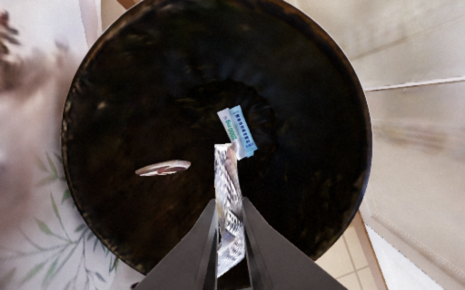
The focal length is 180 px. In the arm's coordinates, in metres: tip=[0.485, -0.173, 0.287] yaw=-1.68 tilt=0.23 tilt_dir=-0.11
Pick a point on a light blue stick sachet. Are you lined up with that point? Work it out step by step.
Light blue stick sachet: at (245, 131)
Spot straight below the gripper: (226, 136)
Gap right in the picture ~ 0.037 m
Gap up in the picture ~ 0.009 m
Picture right, in the arm's axes = (cos(yaw), sin(yaw)) = (cos(-1.68), sin(-1.68)) = (-0.109, -0.994)
Picture up, in the arm's axes = (-sin(yaw), cos(yaw)) = (0.994, -0.109)
Move = gap right * picture right + gap up * picture up = 0.037 * (-0.109, -0.994) + 0.009 * (0.994, -0.109) = (0.005, -0.038) m
Target = tip + move = (0.485, -0.173) + (0.005, -0.038) = (0.490, -0.211) m
Distance to move = sqrt(0.005**2 + (-0.038)**2) = 0.038 m
Lined up (within 0.02 m)? 0.038 >= 0.02, so no
